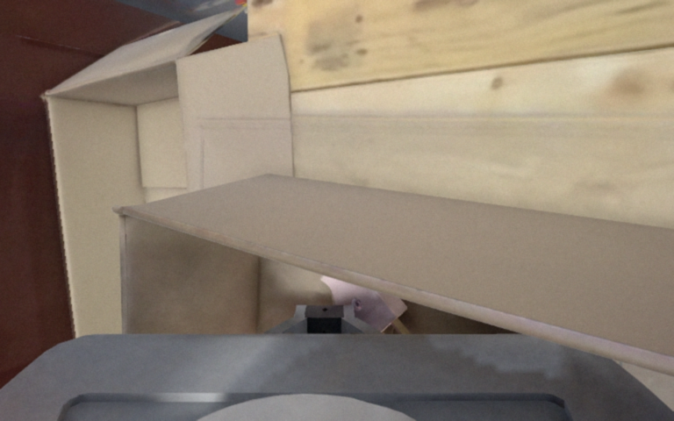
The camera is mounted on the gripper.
<question>Work out how far the point at (237, 119) is from the camera's viewpoint. In centimeters, please. Tell me briefly.</question>
<answer>I'd estimate 26.2 cm.</answer>
<question>Work out how far the point at (440, 195) is from the camera's viewpoint. In centimeters, please. Tell me briefly.</question>
<answer>I'd estimate 19.6 cm.</answer>
<question>Work out how far the point at (644, 160) is from the camera's viewpoint. In centimeters, please. Tell me briefly.</question>
<answer>I'd estimate 15.1 cm.</answer>
<question>Work out how far the point at (312, 103) is from the camera's viewpoint. In centimeters, please. Tell me briefly.</question>
<answer>I'd estimate 23.2 cm.</answer>
<question>Work out how far the point at (182, 288) is from the camera's viewpoint. In centimeters, please. Tell me briefly.</question>
<answer>I'd estimate 21.3 cm.</answer>
<question>Work out how far the point at (161, 50) is from the camera's viewpoint. In centimeters, please. Tell me briefly.</question>
<answer>I'd estimate 33.7 cm.</answer>
<question>Give the 3D distance separating the point at (182, 288) and the point at (161, 50). In centimeters, please. Tell me briefly.</question>
<answer>About 22.6 cm.</answer>
<question>Depth to the point at (305, 245), please. In centimeters, please. Tell me briefly.</question>
<answer>Estimated at 13.2 cm.</answer>
